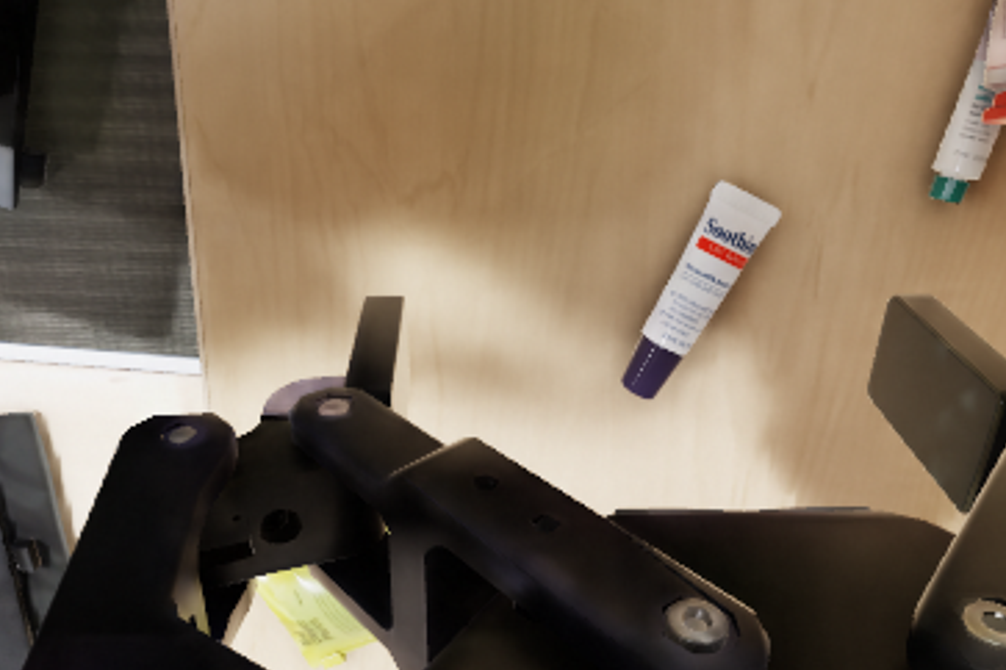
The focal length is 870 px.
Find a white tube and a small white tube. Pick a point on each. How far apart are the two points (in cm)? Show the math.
White tube: pixel (746, 214), depth ≈ 31.6 cm
Small white tube: pixel (963, 161), depth ≈ 29.5 cm
Offset across the image ≈ 6.8 cm
Depth offset = 31.6 − 29.5 = 2.1 cm
Straight-line distance = √(offset across the image² + depth offset²) = √(6.8² + 2.1²) = 7.1 cm
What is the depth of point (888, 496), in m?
0.361
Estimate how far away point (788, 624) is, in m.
0.083
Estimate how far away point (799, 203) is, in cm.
31.8
